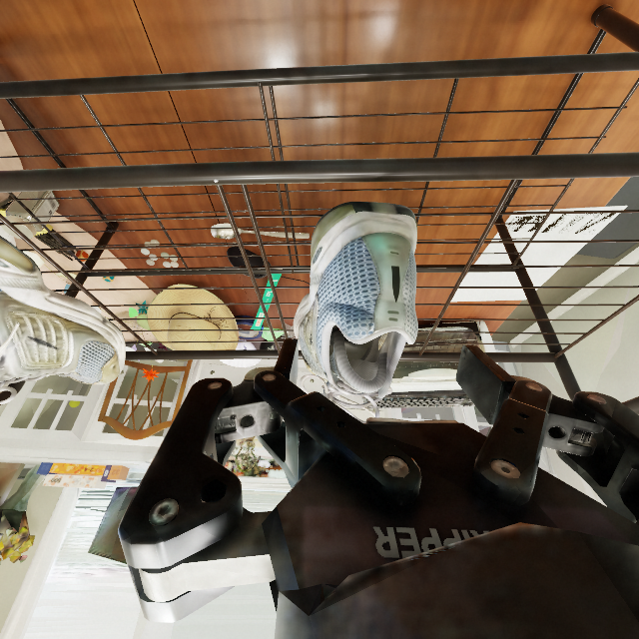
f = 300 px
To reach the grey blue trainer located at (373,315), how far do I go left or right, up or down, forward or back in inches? Right: 0.1 inches, then up: 0.6 inches, then forward: 0.5 inches
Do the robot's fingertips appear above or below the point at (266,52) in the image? Below
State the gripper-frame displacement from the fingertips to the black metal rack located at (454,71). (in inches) Right: 3.8 inches, then up: 7.9 inches, then forward: 7.8 inches
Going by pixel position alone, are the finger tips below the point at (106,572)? No
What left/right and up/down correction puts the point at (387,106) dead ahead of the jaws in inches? Right: 2.7 inches, then up: 8.7 inches
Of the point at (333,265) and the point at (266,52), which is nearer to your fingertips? The point at (333,265)
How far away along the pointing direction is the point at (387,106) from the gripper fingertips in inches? 14.6 inches
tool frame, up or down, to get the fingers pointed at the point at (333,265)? Up
